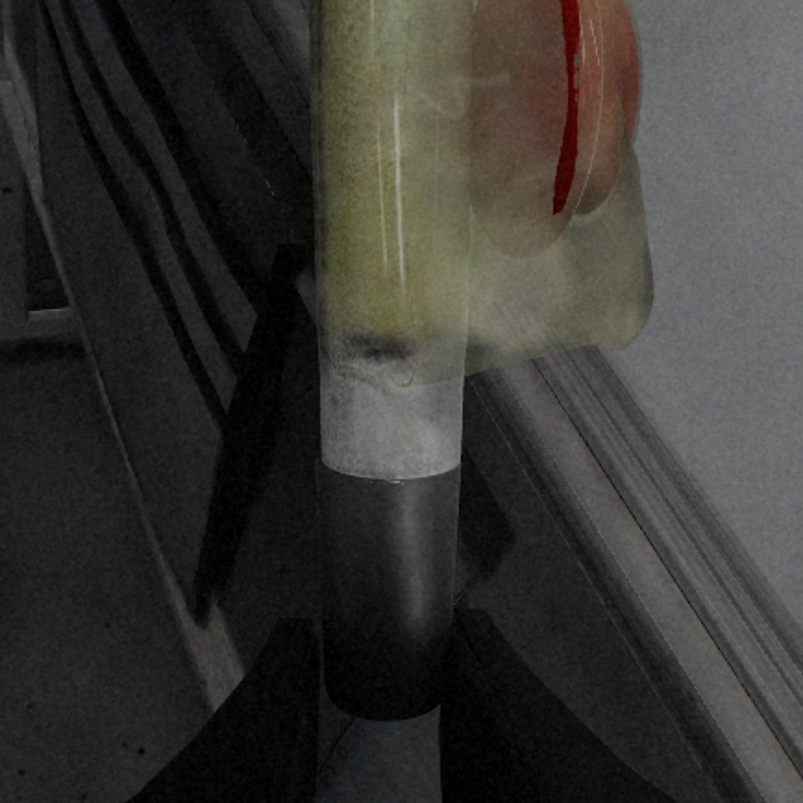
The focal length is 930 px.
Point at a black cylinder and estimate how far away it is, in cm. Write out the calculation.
Position in the image: (393, 559)
Edges: (320, 585), (453, 593)
Apparent span = √((453 - 320)² + (593 - 585)²) = 133 px
True span ≈ 1.5 cm
Distance = focal length · true span / apparent span = 930 · 1.5 / 133 = 10.5 cm
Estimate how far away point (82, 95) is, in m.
0.51
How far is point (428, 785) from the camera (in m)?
0.34
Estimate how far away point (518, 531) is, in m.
0.26
